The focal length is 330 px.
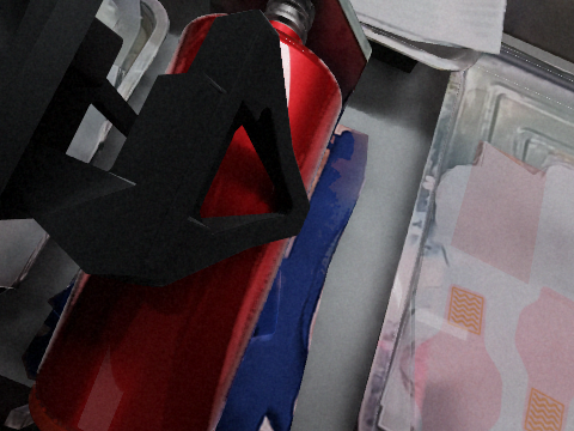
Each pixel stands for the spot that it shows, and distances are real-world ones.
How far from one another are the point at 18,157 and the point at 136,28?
0.268 metres

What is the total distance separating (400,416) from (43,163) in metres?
0.238

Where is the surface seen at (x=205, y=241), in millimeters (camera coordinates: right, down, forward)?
(-20, 6, 82)

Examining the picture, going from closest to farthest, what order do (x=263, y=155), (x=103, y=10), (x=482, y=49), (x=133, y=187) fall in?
(x=133, y=187)
(x=263, y=155)
(x=482, y=49)
(x=103, y=10)

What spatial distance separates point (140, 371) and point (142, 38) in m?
0.264

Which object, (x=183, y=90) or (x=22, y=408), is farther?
(x=22, y=408)

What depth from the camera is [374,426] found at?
0.693ft

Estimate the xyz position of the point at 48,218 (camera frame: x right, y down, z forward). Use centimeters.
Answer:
(-4.8, 0.1, 6.7)

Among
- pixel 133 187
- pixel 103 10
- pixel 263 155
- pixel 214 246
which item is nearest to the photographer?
pixel 133 187

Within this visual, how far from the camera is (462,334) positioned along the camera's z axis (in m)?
0.233

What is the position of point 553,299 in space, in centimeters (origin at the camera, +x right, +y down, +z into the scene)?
(20.2, 6.4, 25.4)

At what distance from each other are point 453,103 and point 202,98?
274 mm

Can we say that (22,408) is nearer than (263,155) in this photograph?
No

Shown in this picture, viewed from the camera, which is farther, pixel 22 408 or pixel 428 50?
pixel 428 50

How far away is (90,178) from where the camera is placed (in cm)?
7.7

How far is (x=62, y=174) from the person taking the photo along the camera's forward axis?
7.8cm

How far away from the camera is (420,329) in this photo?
9.04 inches

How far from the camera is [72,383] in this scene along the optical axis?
0.381ft

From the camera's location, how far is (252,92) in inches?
3.06

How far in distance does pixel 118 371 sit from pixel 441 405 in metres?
0.200

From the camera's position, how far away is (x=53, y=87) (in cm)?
6.3

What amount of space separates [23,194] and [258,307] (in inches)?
3.74

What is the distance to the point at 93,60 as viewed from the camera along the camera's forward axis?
107 mm
